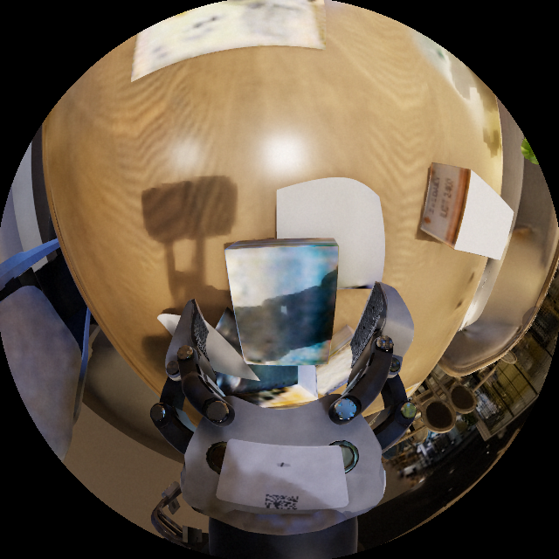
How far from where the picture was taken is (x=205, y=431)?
51 millimetres

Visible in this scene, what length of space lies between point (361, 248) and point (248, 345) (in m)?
0.121

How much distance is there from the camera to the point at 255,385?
0.172 m

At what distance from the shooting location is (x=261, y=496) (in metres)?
0.034

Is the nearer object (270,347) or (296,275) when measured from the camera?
(296,275)

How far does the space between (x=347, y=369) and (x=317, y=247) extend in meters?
0.187

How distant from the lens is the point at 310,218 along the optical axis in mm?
140

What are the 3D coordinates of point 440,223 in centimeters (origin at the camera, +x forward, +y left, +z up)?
(13.6, -15.3, 5.4)

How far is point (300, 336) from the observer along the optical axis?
14.8 cm

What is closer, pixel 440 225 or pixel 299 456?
pixel 299 456

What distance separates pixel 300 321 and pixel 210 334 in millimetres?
72

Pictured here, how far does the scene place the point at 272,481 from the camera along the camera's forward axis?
0.038 m

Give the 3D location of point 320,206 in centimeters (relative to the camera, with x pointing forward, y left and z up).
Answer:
(13.6, -3.1, 5.4)

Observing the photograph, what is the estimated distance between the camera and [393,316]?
0.248 feet

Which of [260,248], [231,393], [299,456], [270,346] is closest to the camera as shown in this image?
[299,456]

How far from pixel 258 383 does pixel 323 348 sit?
7.6 cm

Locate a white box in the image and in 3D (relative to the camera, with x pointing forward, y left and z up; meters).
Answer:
(456, 217), at (0.116, -0.156, 0.055)

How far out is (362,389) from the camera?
56 mm
